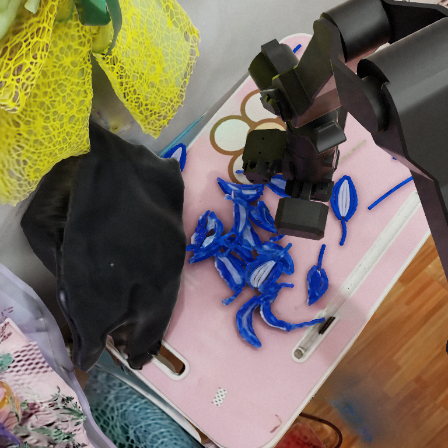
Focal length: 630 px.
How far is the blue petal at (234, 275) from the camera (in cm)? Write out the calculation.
True size ≈ 3.3 cm
Endpoints: (222, 278), (244, 273)
Apparent size = √((244 - 222)² + (278 - 273)²) = 23 px
Distance from the camera = focal length · true size / apparent size = 630 · 3.3 / 23 = 90.4 cm
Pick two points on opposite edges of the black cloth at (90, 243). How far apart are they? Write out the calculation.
True size ≈ 22.0 cm
Endpoints: (37, 256), (183, 223)
Apparent size = √((183 - 37)² + (256 - 223)²) = 150 px
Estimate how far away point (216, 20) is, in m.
0.907
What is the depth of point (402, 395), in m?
1.065
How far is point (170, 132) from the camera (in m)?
1.018
